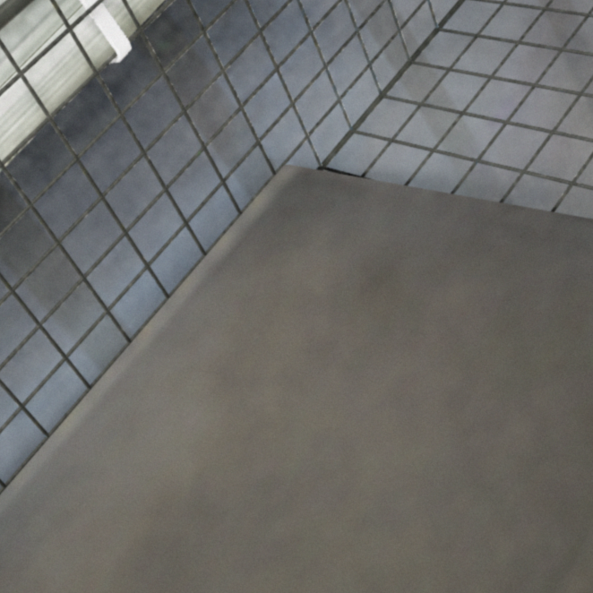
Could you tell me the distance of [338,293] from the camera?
0.819 feet

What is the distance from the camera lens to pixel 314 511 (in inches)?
8.45

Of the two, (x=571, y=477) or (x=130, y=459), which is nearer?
(x=571, y=477)

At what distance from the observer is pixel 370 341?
9.36 inches

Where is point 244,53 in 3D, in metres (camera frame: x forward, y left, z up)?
(0.294, 0.012, 0.058)

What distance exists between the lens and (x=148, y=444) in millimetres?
239

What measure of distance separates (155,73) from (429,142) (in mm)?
89

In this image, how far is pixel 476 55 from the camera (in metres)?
0.344

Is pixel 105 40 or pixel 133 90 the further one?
pixel 133 90

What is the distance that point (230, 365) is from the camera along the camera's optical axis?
0.807ft

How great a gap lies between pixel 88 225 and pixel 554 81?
163 mm

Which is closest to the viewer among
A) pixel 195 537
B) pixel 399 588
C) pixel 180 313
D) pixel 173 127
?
pixel 399 588

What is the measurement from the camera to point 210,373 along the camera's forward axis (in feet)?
0.809

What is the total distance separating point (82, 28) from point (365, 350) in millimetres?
81

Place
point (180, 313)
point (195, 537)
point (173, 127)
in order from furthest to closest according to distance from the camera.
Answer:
point (173, 127)
point (180, 313)
point (195, 537)

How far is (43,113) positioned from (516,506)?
0.110 m

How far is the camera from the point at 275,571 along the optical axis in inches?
8.22

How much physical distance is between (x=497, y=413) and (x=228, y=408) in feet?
0.176

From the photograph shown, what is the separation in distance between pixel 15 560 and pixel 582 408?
10.9 centimetres

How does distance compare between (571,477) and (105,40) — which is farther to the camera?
(105,40)

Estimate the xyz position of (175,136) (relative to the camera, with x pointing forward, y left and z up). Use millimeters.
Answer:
(283, 28, 37)

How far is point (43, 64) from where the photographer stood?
22.6 centimetres

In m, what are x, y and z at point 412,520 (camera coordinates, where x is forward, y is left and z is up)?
(0.207, -0.020, -0.038)
